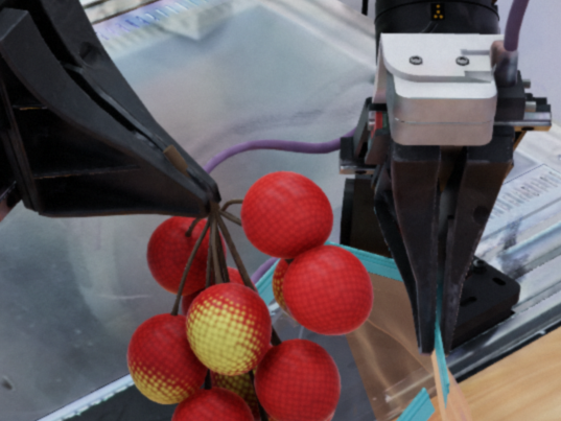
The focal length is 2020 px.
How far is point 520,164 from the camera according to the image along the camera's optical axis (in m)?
1.602

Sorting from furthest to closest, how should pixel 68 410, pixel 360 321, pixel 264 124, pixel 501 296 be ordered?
pixel 264 124 > pixel 501 296 > pixel 68 410 > pixel 360 321

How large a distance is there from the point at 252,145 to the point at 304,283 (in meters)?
0.489

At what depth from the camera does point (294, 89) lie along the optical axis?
5.516 ft

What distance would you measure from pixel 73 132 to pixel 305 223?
0.115 metres

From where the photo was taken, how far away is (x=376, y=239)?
1.299 m

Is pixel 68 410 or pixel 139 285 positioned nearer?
pixel 68 410

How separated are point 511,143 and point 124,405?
0.526m

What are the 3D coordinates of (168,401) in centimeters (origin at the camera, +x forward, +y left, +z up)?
(88.6, 4.9, -8.4)

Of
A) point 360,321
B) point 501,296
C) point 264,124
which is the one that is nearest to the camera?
point 360,321

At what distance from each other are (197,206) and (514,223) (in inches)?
27.18

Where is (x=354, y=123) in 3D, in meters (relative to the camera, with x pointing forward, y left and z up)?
(1.641, -0.060, 0.070)

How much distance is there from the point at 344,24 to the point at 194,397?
0.932 metres

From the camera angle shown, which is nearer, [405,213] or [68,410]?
[405,213]

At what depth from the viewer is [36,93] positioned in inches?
33.66

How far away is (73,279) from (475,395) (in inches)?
11.85

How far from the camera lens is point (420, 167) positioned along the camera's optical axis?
0.870 metres

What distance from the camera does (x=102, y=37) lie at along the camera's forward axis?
5.719 feet

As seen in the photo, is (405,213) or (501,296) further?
(501,296)

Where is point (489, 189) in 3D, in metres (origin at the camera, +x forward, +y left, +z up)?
(0.886, -0.092, 0.009)

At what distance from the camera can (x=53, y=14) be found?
0.865m

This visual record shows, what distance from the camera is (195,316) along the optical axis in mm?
865

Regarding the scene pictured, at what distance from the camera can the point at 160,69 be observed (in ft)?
5.569
